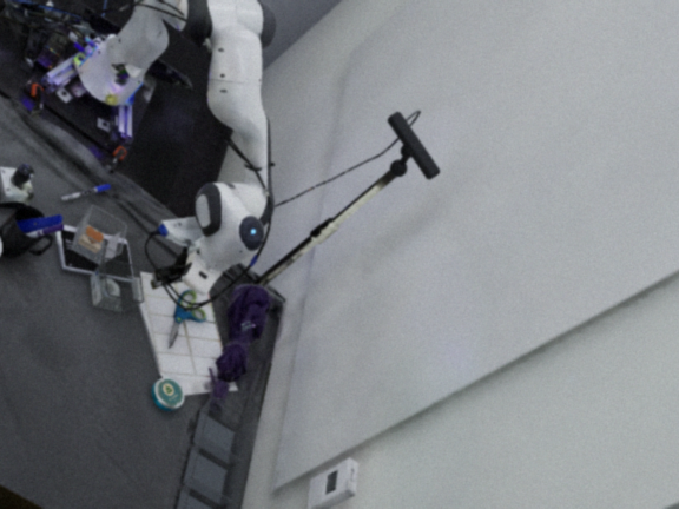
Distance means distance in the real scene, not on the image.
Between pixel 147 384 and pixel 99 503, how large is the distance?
333 millimetres

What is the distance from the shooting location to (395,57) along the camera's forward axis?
324.0 centimetres

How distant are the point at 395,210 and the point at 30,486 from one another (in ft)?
3.65

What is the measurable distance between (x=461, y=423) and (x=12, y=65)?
56.78 inches

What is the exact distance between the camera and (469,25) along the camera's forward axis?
2.95 metres

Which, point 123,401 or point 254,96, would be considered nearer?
point 254,96

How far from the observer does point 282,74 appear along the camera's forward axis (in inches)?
163.51

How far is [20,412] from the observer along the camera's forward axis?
6.737ft

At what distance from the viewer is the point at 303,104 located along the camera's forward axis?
12.221 ft

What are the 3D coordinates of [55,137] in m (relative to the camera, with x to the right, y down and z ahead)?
(-0.690, -0.286, 2.491)

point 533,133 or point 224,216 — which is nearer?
point 224,216

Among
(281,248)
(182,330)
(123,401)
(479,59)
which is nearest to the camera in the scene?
(123,401)

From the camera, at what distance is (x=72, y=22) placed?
9.102ft

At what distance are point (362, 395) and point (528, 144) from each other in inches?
26.20

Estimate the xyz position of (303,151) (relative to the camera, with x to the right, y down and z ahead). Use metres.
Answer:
(-0.120, -0.343, 3.430)

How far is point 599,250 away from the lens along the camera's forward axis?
188.2 centimetres

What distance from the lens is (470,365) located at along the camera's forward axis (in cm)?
196.6
